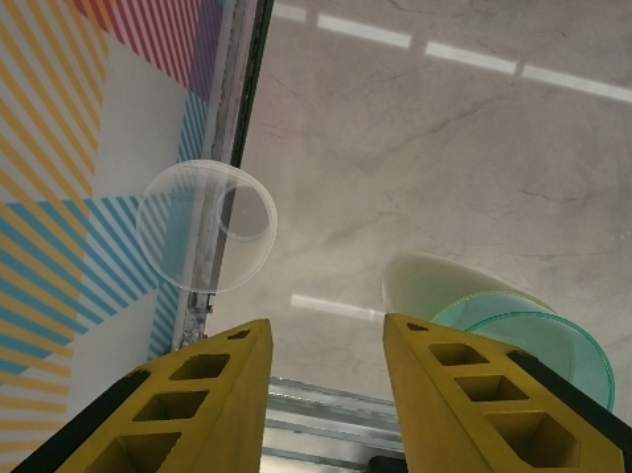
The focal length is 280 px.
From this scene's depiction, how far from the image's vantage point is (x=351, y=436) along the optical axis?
0.289 metres

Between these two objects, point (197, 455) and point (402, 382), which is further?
point (402, 382)

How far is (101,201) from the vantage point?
17.4cm

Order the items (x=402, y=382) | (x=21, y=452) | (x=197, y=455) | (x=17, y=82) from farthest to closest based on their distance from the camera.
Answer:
(x=21, y=452) > (x=17, y=82) > (x=402, y=382) > (x=197, y=455)

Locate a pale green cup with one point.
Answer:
[419,275]

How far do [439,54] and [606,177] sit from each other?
0.173m

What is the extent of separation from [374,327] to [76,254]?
219 mm

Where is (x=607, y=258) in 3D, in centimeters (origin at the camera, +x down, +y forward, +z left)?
(1.8, 23.5, -25.5)

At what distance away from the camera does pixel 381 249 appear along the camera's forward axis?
0.241m

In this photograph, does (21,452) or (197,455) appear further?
(21,452)

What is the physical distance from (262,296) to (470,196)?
0.196 metres

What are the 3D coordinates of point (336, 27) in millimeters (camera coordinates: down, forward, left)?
(-161, 207, -17)

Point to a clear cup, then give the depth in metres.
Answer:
(192, 219), 0.209 metres

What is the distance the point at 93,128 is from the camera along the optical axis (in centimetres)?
15.5

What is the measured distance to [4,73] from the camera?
10.9 centimetres

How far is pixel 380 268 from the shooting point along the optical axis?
24.4cm

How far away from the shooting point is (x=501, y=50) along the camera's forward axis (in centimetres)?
20.6

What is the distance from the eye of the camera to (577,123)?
0.702ft

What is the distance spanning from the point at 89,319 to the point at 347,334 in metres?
0.188
